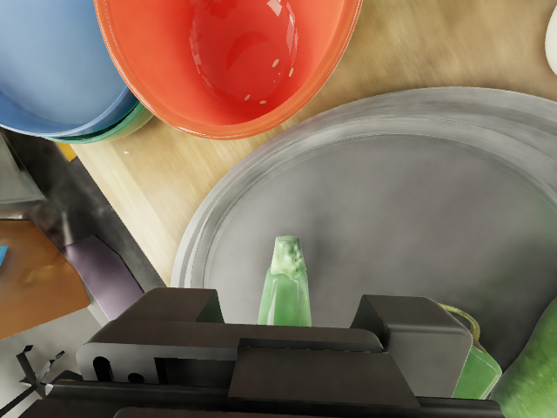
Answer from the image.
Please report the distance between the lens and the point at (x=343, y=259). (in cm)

13.2 cm

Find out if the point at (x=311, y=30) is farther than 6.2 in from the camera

No

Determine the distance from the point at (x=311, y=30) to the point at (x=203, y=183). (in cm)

12.2 cm

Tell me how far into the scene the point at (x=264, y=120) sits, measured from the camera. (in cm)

7.1 cm

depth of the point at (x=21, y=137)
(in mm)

1075 mm

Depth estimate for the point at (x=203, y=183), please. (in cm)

13.9 cm

